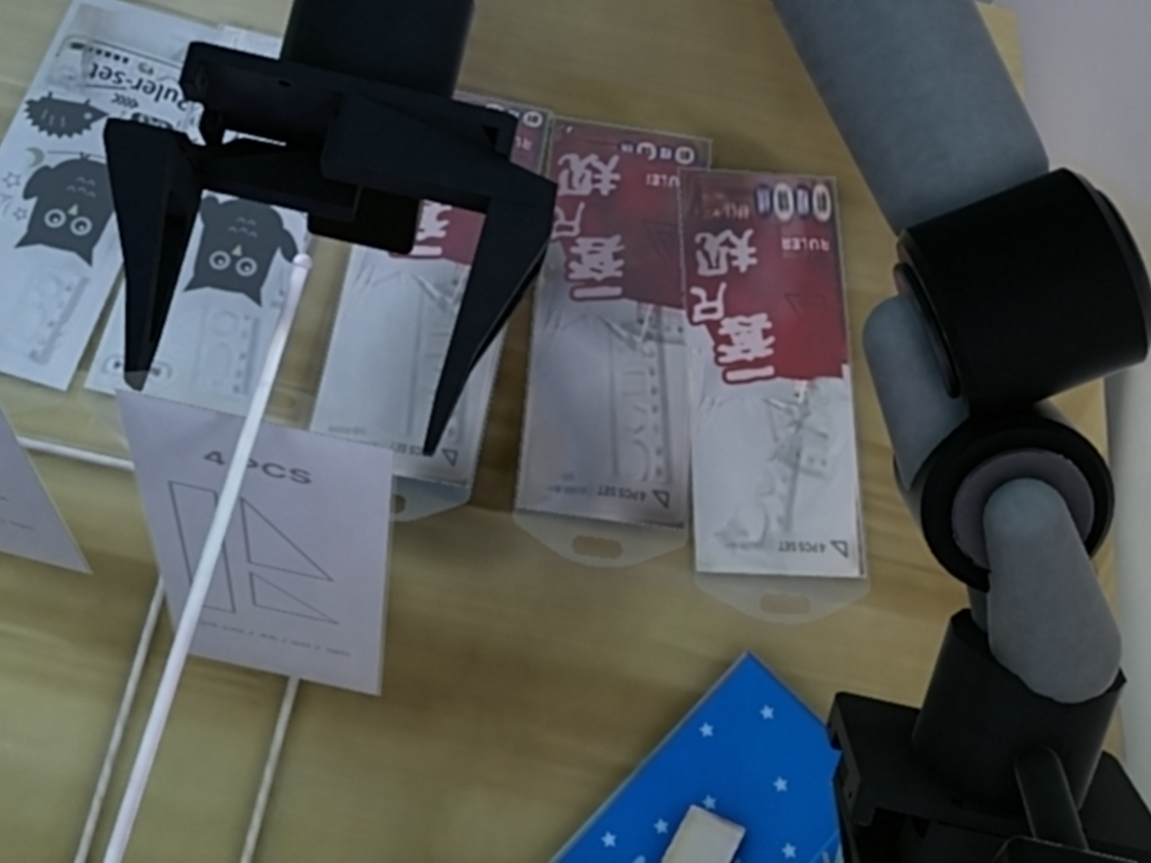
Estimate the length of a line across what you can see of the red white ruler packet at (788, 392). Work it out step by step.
Physical size ≈ 8.4 cm
Opposite edges: (685, 397), (854, 390)
Apparent size = √((854 - 685)² + (397 - 390)²) = 169 px
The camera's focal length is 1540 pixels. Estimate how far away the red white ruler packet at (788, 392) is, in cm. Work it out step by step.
Distance = focal length · physical size / apparent size = 1540 · 8.4 / 169 = 76.5 cm
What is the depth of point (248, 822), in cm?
63.6
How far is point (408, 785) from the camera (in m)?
0.65
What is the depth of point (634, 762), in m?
0.66
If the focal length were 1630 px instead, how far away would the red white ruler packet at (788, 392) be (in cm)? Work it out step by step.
Distance = focal length · physical size / apparent size = 1630 · 8.4 / 169 = 81.0 cm
